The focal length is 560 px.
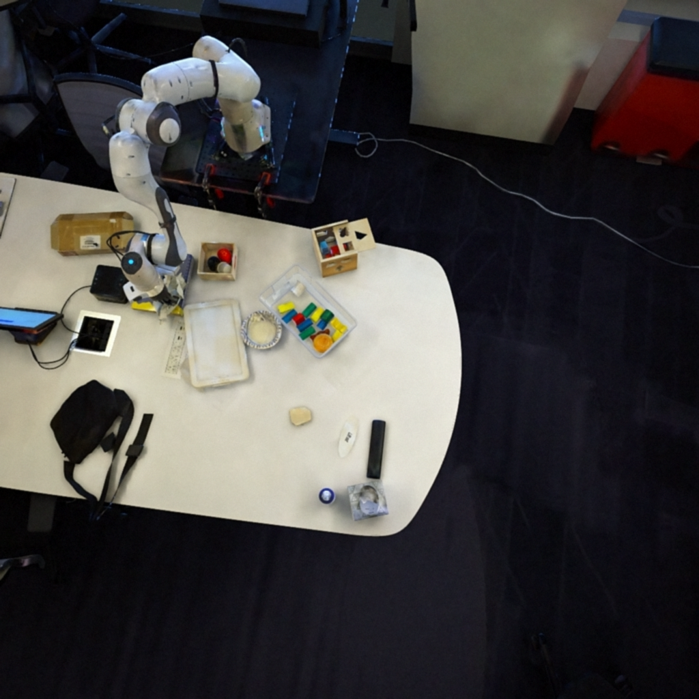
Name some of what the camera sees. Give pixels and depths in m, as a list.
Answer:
- black pouch (72, 422): 1.942 m
- white rectangular container (217, 324): 2.074 m
- patterned bowl (269, 328): 2.095 m
- clear bin (276, 291): 2.074 m
- wooden shape sorter box (354, 247): 2.046 m

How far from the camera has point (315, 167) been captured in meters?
2.116

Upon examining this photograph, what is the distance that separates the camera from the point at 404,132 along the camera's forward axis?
10.558 ft

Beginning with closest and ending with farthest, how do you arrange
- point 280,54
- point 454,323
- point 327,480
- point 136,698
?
point 327,480 < point 454,323 < point 280,54 < point 136,698

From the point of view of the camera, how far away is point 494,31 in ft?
7.916

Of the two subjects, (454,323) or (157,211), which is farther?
(454,323)

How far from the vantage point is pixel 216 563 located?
257.1 cm

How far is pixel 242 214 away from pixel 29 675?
2402 millimetres

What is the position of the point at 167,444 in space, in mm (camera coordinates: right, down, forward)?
(-645, 337, 1976)

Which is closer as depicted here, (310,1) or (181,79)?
(181,79)

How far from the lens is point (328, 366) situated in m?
2.058

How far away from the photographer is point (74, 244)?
83.84 inches

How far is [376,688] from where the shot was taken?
95.82 inches

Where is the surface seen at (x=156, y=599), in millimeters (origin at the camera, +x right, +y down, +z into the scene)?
(-874, 1133, 2527)

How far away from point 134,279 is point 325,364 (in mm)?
720

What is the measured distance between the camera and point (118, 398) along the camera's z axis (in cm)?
199.9

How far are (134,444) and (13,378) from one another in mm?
526

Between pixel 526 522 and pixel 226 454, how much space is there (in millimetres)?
1498
